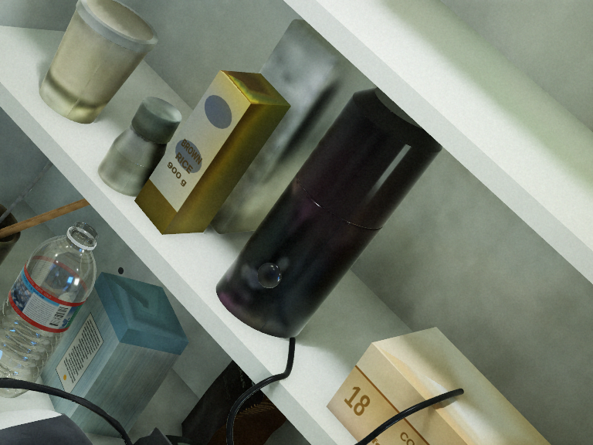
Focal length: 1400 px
Please report the distance between the lens and the spice jar seen at 146,133.
(a) 2.59 metres (b) 1.22 metres

b

Is it the tall rice box seen at 192,184 or the stirrer seen at 48,217 that's farther from the camera?
(a) the stirrer (b) the tall rice box

a

Compute the depth of the plastic water bottle seen at 46,271 in camera coordinates.
(a) 0.77 metres (b) 1.24 metres

b

Estimate how far from the lens the cup seen at 89,71 is.
(a) 2.40 metres (b) 1.28 metres (c) 4.51 metres

b

From this vantage point, how far off is the black cord seen at 292,352?
(a) 0.80 metres (b) 1.17 metres (c) 0.55 metres (d) 1.72 metres

b

How far back from the lens is the spot at 426,133?
(a) 0.35 metres (b) 1.10 metres (c) 0.20 metres (d) 0.62 metres

b

